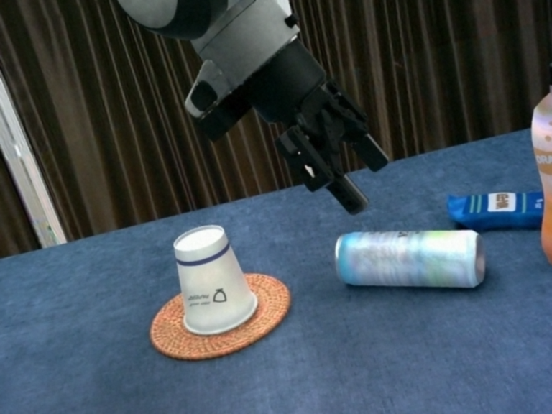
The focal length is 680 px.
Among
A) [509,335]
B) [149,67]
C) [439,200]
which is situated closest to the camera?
[509,335]

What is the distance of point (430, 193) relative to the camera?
90.1 centimetres

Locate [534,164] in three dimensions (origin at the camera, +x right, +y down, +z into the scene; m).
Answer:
(0.343, -0.057, 0.907)

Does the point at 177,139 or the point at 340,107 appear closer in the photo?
the point at 340,107

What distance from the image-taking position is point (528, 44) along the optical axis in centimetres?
125.0

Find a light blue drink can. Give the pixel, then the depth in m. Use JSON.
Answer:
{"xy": [369, 257], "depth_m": 0.699}

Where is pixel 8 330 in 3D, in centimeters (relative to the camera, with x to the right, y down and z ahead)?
(-32.7, 15.1, 83.7)

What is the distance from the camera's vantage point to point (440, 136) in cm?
127.6

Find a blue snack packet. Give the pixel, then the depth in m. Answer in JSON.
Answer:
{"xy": [525, 215], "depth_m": 0.751}

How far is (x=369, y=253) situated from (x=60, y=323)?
0.387m

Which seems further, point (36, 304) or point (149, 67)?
point (149, 67)

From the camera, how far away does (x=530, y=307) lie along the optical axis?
630 mm

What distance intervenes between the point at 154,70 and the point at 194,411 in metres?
0.715

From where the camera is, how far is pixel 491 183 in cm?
88.4

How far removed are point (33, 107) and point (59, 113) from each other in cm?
4.5

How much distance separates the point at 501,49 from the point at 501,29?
35 millimetres

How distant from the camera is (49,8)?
1132mm

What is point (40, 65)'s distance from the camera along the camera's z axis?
117.1cm

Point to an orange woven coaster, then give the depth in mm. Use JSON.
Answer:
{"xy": [187, 348], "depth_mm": 697}

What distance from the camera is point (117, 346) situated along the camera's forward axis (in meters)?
0.743
